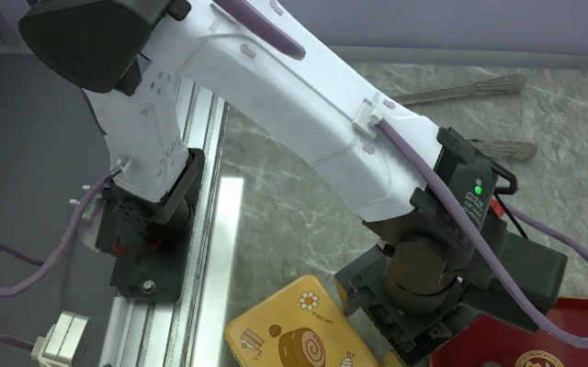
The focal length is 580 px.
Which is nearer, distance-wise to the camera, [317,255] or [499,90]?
[317,255]

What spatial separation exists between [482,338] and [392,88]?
0.353m

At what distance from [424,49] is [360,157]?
553mm

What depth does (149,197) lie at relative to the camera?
548 millimetres

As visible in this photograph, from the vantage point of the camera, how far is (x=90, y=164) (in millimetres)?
763

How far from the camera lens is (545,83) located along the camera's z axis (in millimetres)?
798

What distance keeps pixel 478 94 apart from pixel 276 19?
1.757ft

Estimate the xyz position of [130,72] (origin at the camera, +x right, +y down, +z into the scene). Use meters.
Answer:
(-0.102, -0.070, 0.364)

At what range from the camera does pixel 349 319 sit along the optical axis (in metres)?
0.654

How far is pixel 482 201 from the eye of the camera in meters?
0.372

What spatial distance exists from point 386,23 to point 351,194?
50.1 cm

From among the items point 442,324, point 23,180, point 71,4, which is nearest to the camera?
point 71,4

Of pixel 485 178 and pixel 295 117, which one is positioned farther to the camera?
pixel 485 178

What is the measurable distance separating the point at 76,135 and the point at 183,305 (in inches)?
11.45

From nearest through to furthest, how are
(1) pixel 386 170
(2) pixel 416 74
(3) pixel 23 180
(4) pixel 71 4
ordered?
(4) pixel 71 4 < (1) pixel 386 170 < (3) pixel 23 180 < (2) pixel 416 74

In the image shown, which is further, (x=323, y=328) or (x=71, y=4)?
(x=323, y=328)

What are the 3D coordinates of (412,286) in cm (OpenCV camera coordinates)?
(9.3, 8.1, 45.3)

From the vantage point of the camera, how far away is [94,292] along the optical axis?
0.678 meters

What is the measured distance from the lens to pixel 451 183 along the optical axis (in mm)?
360

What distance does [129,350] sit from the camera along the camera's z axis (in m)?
0.646

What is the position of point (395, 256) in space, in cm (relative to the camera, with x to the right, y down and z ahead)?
(6.9, 5.0, 39.4)

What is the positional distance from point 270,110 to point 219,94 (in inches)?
1.35

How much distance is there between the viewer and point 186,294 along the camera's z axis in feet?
2.210
